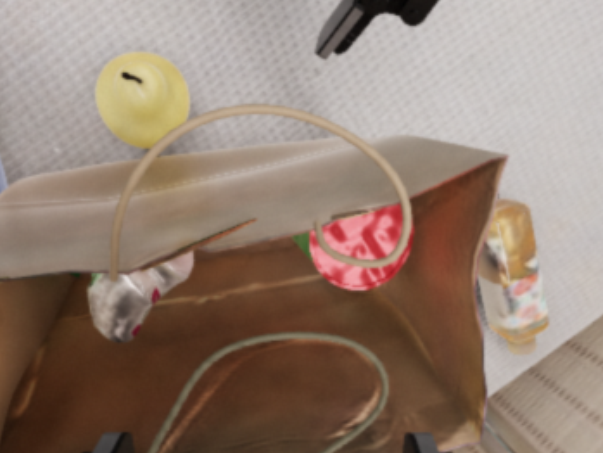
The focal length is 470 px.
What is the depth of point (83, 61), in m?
0.406
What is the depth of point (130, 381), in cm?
30.6
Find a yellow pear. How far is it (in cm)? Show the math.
Position in the image: (161, 101)
Opposite edges: (105, 123), (177, 68)
Size in pixels = sqrt((177 - 105)**2 + (123 - 68)**2) = 91 px
Physical size ~ 7.3 cm
Distance from the camera = focal length * physical size / size in pixels = 470 * 7.3 / 91 = 37.7 cm
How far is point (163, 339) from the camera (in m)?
0.346
